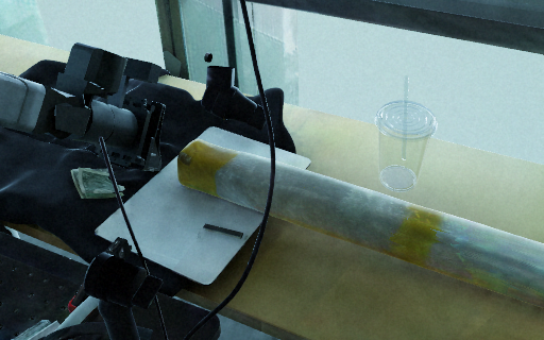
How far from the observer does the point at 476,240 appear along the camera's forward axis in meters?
0.74

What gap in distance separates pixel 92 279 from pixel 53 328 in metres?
0.23

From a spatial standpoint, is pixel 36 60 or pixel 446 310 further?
pixel 36 60

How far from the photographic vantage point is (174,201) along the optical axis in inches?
35.03

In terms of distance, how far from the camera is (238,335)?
1.56 m

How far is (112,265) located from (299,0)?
70.5 cm

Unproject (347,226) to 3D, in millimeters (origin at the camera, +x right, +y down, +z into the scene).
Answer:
(101, 75, 790)

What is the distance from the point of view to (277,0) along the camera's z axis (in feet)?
3.45

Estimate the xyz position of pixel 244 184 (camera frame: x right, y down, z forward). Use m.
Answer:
(-0.038, 0.020, 0.839)

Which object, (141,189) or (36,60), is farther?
(36,60)

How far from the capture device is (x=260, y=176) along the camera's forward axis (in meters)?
0.84

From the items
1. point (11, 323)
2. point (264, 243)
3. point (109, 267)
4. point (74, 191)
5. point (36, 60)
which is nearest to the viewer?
point (109, 267)

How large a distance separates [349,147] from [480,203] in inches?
9.28

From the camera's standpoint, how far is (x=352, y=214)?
784 mm

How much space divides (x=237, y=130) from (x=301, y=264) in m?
0.31

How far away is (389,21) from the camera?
97.4 centimetres

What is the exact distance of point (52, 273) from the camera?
769 mm
